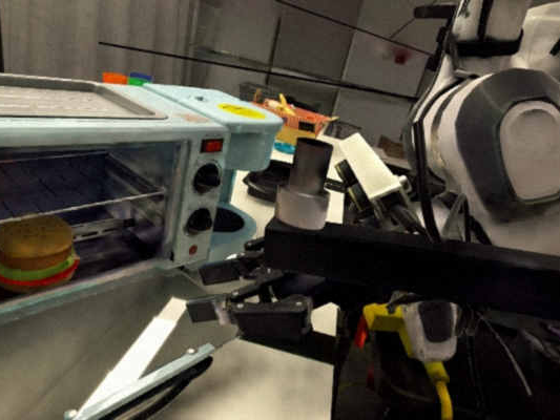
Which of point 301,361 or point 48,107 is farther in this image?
point 301,361

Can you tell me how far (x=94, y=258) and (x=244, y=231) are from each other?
0.206m

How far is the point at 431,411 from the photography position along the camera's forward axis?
0.405 meters

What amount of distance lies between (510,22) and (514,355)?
15.19 inches

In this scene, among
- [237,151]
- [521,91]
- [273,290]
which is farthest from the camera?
[237,151]

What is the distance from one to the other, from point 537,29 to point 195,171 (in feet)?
1.660

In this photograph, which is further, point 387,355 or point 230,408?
point 387,355

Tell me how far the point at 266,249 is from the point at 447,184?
0.222 m

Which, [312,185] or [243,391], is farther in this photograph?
[243,391]

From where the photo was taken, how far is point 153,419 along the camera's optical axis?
324mm

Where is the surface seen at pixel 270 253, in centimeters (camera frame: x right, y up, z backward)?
(-0.5, -2.1, -19.7)

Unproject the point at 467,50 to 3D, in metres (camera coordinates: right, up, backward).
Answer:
(0.178, 0.151, -0.385)

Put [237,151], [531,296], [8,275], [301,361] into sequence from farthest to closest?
[237,151], [301,361], [8,275], [531,296]

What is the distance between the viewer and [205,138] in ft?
1.397

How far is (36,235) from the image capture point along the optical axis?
1.200 feet

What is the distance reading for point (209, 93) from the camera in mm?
584

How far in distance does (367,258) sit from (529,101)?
0.616ft

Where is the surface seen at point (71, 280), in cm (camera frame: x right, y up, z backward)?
(-21.4, -7.3, -40.8)

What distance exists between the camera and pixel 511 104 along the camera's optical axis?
27.7 centimetres

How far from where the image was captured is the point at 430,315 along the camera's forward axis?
0.987ft

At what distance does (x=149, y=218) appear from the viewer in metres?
0.471

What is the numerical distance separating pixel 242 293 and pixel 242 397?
0.361ft

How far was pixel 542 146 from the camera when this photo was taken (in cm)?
27.8
